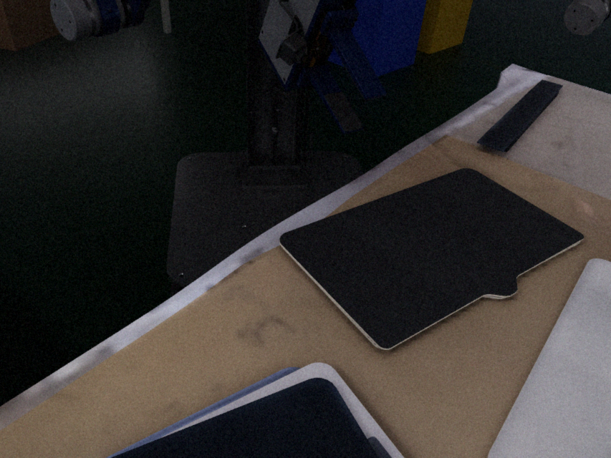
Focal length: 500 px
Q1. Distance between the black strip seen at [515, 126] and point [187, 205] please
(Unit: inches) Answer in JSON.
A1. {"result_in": 31.5}

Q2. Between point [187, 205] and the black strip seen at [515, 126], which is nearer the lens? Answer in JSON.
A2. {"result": "black strip seen at [515, 126]"}

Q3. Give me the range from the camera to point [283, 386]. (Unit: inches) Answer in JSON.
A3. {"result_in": 13.6}

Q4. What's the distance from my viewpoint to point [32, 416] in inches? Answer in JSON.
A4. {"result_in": 12.9}

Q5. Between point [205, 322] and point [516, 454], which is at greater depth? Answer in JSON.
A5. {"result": "point [205, 322]"}

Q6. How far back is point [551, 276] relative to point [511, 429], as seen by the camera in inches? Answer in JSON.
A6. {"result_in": 5.2}

